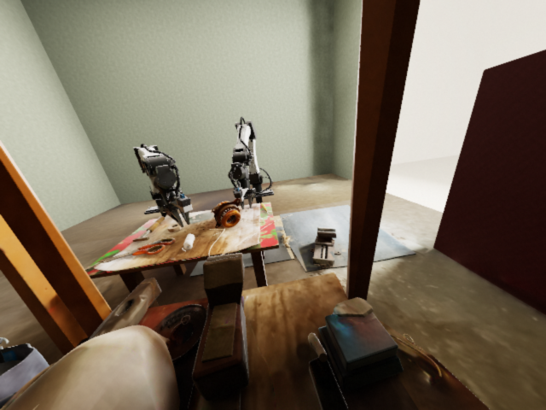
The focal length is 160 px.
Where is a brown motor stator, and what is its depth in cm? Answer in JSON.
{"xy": [225, 213], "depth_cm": 63.3}
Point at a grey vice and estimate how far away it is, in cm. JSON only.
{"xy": [324, 251], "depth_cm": 91.2}
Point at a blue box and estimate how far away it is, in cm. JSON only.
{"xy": [377, 374], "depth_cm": 28.1}
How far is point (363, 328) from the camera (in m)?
0.309
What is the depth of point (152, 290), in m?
0.484
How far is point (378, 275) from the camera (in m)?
0.766
